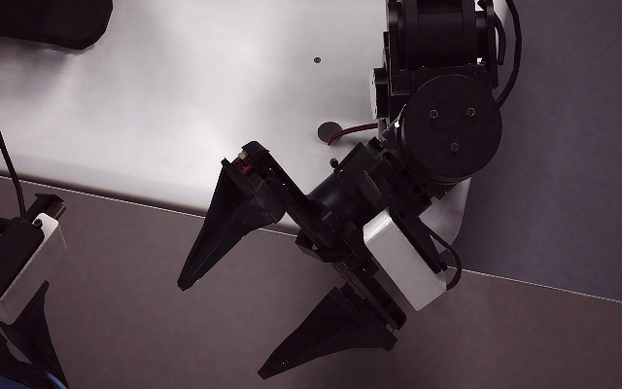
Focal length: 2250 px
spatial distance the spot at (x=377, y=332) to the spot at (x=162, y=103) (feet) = 1
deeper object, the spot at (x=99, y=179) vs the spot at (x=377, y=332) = spot at (x=99, y=179)
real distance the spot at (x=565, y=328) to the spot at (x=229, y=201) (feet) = 1
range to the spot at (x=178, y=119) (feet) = 6
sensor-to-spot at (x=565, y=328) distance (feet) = 5
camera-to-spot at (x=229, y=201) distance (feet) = 5
